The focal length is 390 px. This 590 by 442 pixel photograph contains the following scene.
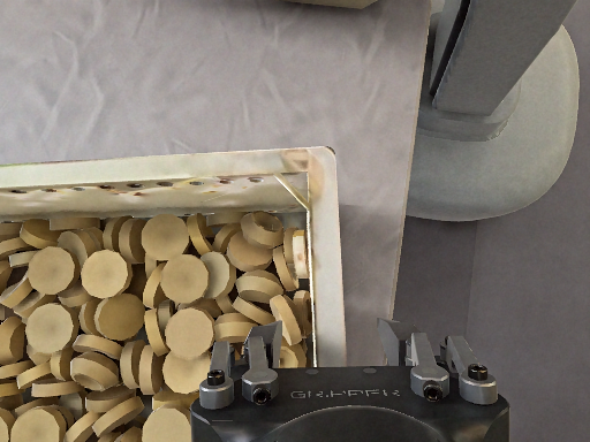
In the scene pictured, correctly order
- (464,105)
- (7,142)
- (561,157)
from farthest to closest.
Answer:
(561,157)
(464,105)
(7,142)

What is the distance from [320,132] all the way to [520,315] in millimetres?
969

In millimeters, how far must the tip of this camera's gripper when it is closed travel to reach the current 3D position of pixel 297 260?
70

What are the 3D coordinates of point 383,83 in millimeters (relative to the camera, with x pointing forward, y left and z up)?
(375, -84, 131)

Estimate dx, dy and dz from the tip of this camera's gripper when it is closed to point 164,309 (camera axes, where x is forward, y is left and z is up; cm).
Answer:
(8.1, 12.4, -1.1)

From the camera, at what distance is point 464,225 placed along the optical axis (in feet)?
3.607

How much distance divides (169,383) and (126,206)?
0.462 feet

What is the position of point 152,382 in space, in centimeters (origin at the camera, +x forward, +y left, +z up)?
(30.0, 10.8, -12.3)

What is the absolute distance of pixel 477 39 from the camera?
1.847ft

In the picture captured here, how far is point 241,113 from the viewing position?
378 millimetres

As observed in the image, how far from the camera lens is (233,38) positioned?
0.389 metres

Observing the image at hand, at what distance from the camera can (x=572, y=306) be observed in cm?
106.1

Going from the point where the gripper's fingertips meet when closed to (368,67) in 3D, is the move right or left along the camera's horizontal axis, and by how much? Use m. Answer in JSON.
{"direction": "right", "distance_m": 0.050}

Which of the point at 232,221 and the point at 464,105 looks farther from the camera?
the point at 464,105

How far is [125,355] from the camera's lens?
313 millimetres

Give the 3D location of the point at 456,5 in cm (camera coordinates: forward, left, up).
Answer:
(57.9, -23.8, 31.8)

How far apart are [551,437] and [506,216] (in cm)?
58.5

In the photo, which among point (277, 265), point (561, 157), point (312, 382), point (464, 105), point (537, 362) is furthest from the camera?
point (537, 362)

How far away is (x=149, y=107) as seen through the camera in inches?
15.09

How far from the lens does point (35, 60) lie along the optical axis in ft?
1.299

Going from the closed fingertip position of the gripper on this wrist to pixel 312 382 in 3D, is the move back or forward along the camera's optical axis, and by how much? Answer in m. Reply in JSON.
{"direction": "back", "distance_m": 0.103}

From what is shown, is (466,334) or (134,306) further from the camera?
(466,334)

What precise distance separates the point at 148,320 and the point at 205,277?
56 mm

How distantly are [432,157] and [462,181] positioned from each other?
0.083 meters

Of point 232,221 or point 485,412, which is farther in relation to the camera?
point 232,221

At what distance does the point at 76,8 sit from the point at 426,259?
965 millimetres

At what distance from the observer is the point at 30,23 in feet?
1.318
